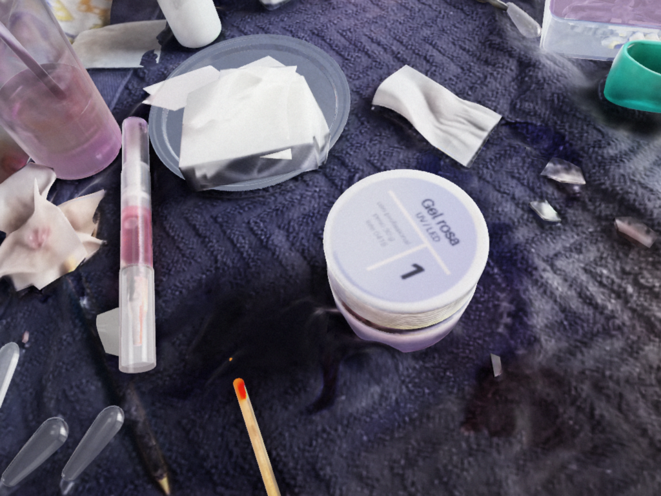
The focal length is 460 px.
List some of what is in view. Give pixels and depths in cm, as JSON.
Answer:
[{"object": "stained crumpled tissue", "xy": [66, 232], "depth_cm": 18.8}, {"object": "crumpled white wipe", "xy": [455, 125], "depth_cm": 21.4}, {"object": "pink cuticle oil pen", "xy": [141, 214], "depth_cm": 19.5}]

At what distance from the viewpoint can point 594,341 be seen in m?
0.168

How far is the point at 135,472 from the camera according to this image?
0.161 meters

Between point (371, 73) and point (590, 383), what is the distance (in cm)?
17.3

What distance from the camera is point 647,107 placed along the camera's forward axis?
193 millimetres

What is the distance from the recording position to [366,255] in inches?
5.50

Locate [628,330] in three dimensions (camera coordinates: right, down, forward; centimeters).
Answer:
(11.0, 3.0, 16.9)

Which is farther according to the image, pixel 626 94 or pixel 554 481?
pixel 626 94

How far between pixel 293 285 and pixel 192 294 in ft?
0.140

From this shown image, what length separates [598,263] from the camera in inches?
7.15

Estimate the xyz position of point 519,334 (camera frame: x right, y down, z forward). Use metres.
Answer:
(0.069, 0.032, 0.168)

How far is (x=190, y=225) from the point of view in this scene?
20.4 centimetres

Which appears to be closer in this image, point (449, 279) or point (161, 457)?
point (449, 279)

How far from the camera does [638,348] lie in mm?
166

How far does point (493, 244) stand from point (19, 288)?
193 millimetres

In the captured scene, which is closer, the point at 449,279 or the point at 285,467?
the point at 449,279

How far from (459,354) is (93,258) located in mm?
157

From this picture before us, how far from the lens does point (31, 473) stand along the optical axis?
6.43 inches
